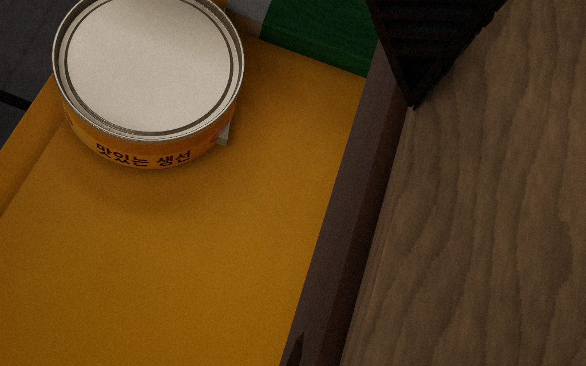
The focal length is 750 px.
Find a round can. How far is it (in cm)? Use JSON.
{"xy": [177, 85], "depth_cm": 29.5}
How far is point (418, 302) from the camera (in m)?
0.131
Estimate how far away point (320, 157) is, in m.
0.325
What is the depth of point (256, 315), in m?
0.293
